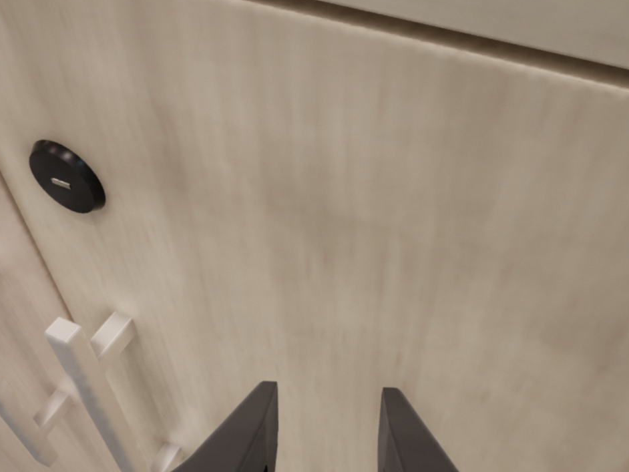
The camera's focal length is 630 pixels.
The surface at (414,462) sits 8.1 centimeters from the camera.
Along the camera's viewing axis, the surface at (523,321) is 12.1 centimeters out.
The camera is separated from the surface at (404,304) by 13.4 centimeters.
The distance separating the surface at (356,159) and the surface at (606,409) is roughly 7.3 centimeters.
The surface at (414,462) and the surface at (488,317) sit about 5.0 centimeters from each other.
